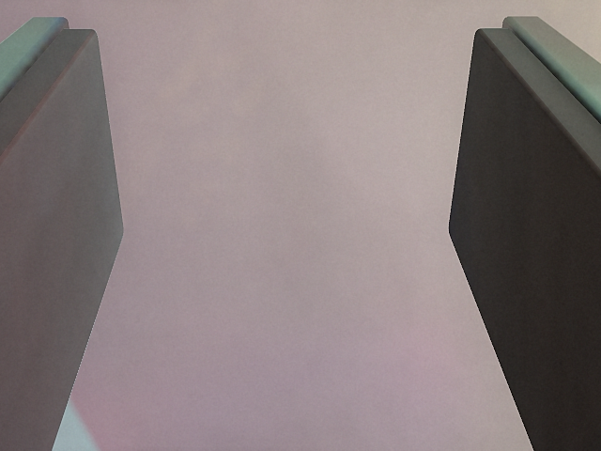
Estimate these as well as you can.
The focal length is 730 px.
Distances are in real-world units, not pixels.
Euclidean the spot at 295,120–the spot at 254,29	2 cm.
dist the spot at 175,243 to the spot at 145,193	1 cm.
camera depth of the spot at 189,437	15 cm.
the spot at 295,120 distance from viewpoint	14 cm.
